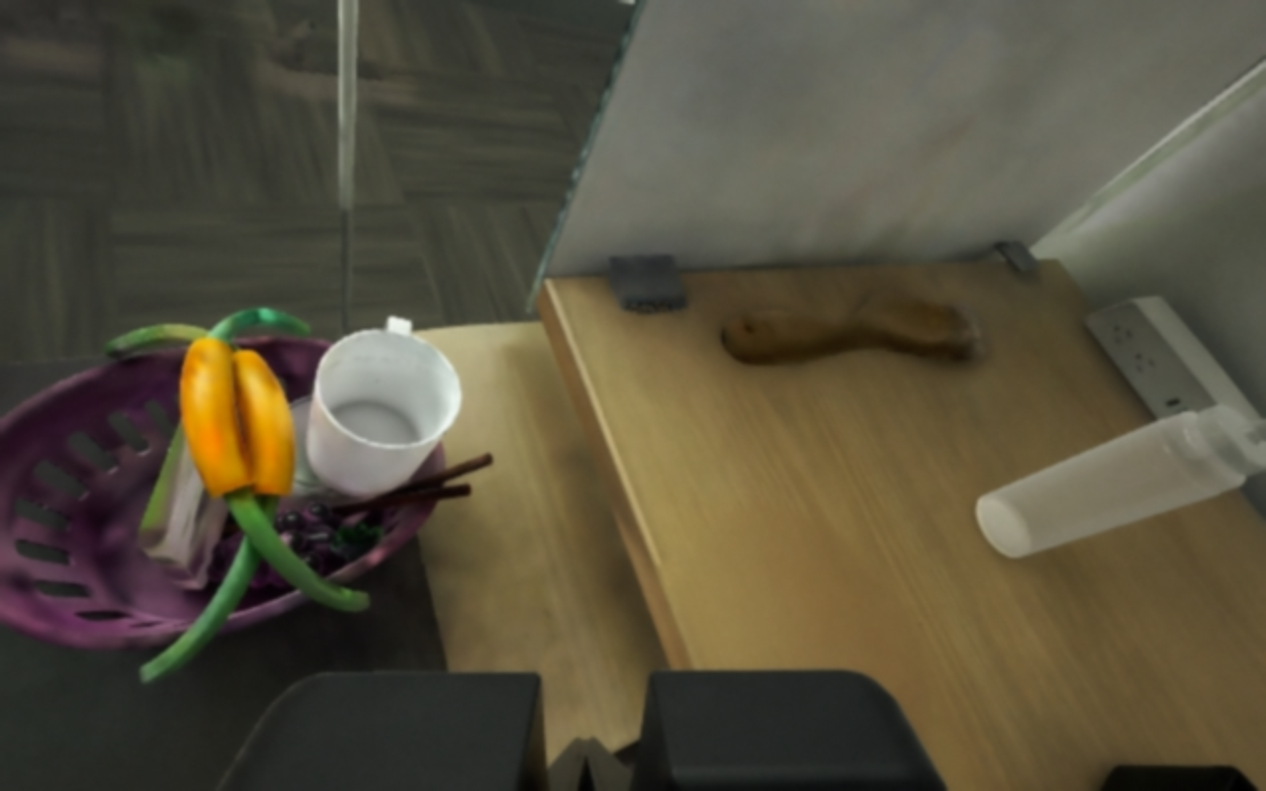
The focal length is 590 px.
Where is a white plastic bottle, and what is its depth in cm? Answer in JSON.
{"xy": [1126, 495], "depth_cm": 37.3}
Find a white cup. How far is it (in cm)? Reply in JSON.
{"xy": [386, 400], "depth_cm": 36.9}
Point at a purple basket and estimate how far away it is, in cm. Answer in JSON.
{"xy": [238, 465], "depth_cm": 24.9}
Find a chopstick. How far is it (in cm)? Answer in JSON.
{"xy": [471, 465], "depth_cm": 35.0}
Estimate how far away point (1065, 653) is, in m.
0.426
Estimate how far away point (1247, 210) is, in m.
0.648
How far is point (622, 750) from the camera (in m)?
0.407
